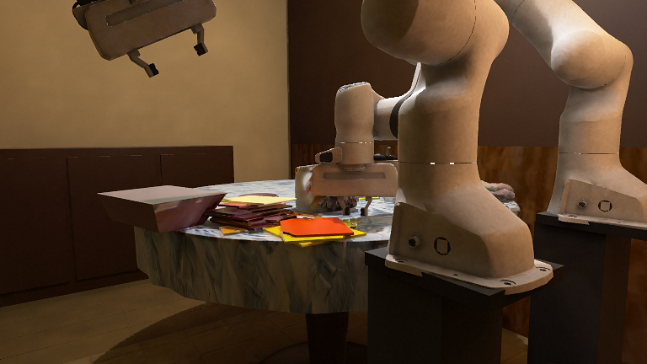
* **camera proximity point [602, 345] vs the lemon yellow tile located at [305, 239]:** The lemon yellow tile located at [305, 239].
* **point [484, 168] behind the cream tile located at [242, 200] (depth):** 0.927 metres.
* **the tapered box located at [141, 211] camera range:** 0.785 metres.
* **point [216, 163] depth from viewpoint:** 2.628 metres.
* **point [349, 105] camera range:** 0.824 metres.
